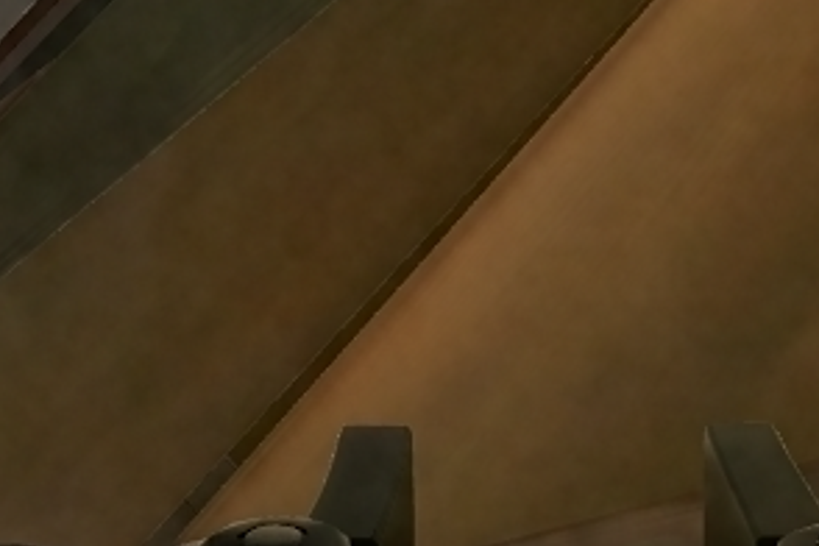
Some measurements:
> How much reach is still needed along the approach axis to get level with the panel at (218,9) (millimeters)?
roughly 49 millimeters
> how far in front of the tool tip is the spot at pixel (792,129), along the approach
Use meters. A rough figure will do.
roughly 0.17 meters
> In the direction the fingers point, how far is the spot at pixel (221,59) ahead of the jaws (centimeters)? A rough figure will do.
roughly 5 centimeters
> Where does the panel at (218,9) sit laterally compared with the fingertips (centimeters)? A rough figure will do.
5 centimeters left
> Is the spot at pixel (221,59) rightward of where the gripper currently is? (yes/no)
no
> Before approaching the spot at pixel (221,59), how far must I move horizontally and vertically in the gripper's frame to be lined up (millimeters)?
46 millimeters left and 46 millimeters up
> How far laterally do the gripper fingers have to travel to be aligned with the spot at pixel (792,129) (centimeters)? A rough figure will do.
5 centimeters right
